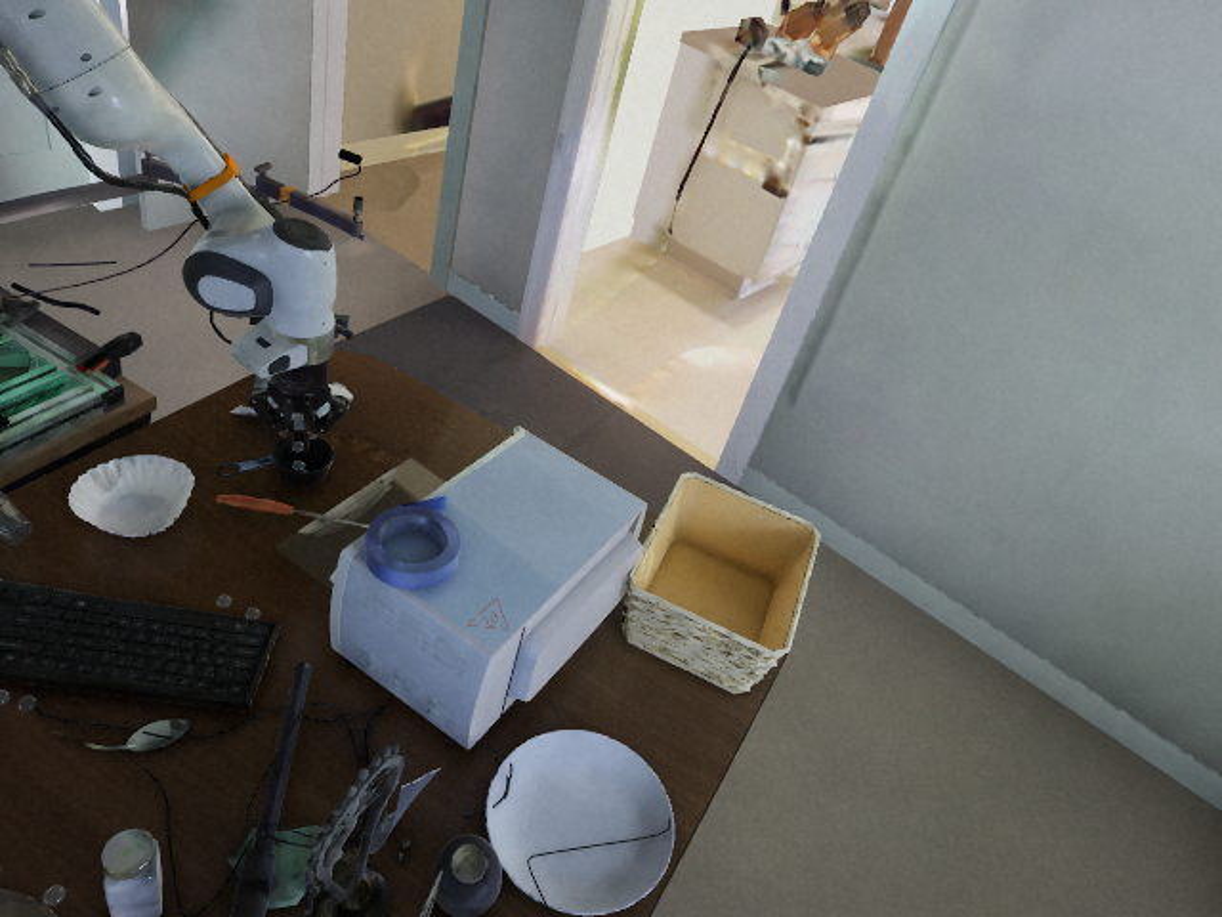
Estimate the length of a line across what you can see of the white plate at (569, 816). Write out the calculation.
True span ≈ 22.1 cm
Opposite edges: (487, 825), (673, 819)
Span in the image = √((673 - 487)² + (825 - 819)²) = 186 px
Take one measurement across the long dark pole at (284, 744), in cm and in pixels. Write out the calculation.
True span ≈ 18.6 cm
Opposite edges: (268, 821), (303, 663)
Span in the image = √((303 - 268)² + (821 - 663)²) = 162 px
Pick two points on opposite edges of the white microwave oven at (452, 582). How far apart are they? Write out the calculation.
True span ≈ 40.6 cm
Opposite edges: (347, 667), (592, 470)
Span in the image = √((592 - 347)² + (667 - 470)²) = 314 px
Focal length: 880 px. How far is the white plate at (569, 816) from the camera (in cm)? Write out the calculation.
Depth = focal length × true span / span in the image = 880 × 22.1 / 186 = 104.6 cm
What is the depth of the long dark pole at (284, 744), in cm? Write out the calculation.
Depth = focal length × true span / span in the image = 880 × 18.6 / 162 = 101.0 cm
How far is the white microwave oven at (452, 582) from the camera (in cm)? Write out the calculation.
Depth = focal length × true span / span in the image = 880 × 40.6 / 314 = 113.8 cm
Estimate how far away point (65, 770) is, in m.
0.94
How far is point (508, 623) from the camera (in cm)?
98.2
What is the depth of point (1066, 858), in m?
2.08
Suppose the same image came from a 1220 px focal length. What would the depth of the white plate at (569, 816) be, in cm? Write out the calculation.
Depth = focal length × true span / span in the image = 1220 × 22.1 / 186 = 145.0 cm
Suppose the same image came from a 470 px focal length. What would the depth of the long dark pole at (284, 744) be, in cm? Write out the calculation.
Depth = focal length × true span / span in the image = 470 × 18.6 / 162 = 54.0 cm
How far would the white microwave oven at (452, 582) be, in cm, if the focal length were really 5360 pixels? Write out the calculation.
Depth = focal length × true span / span in the image = 5360 × 40.6 / 314 = 693.0 cm
